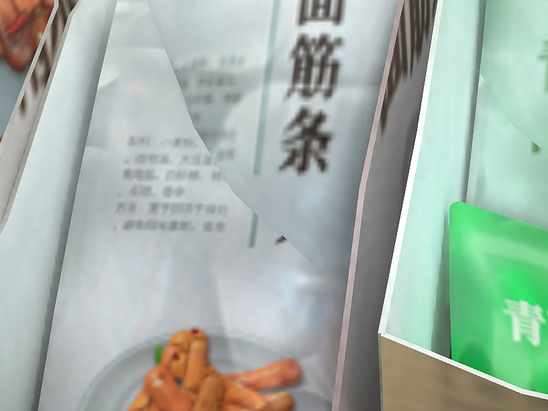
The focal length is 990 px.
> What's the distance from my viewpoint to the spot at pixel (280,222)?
Approximately 21.6 cm.
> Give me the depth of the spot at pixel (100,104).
Approximately 23.1 cm.
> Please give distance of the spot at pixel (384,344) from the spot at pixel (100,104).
Approximately 10.8 cm.
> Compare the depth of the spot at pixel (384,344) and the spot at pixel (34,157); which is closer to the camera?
The spot at pixel (384,344).
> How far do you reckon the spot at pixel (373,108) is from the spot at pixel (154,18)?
Approximately 5.9 cm.
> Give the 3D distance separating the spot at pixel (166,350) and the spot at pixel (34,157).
Approximately 5.0 cm.
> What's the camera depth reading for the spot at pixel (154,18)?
Approximately 23.7 cm.
